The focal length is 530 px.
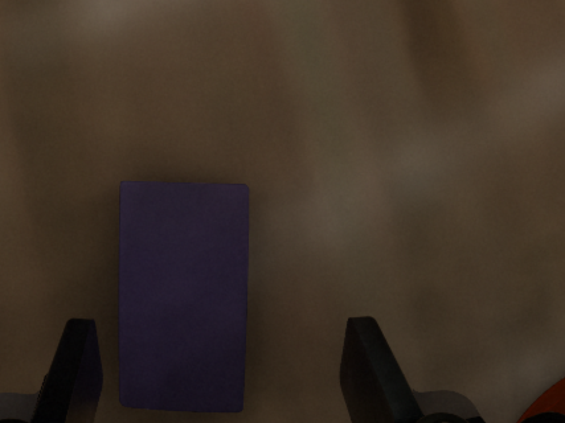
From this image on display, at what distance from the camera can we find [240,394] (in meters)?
0.158

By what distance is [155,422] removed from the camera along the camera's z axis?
19.2cm

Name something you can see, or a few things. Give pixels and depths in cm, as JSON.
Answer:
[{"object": "purple block", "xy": [185, 243], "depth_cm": 15.5}]

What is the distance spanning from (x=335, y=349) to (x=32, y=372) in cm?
11.6

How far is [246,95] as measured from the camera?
0.637ft

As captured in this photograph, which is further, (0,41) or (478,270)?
(478,270)

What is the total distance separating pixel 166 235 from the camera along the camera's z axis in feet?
0.505

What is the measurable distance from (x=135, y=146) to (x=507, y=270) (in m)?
0.157

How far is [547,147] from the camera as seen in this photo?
0.212 meters

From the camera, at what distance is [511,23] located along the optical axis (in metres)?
0.209

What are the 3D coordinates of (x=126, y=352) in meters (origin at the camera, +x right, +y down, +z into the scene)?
(-0.046, 0.044, 0.153)

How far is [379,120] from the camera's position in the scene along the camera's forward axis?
0.201m

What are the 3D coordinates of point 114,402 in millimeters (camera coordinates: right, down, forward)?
(-61, 75, 190)

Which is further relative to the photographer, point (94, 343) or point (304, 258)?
point (304, 258)

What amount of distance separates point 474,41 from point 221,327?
0.151m

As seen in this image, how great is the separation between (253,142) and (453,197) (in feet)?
0.269

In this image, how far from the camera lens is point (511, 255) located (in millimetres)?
210
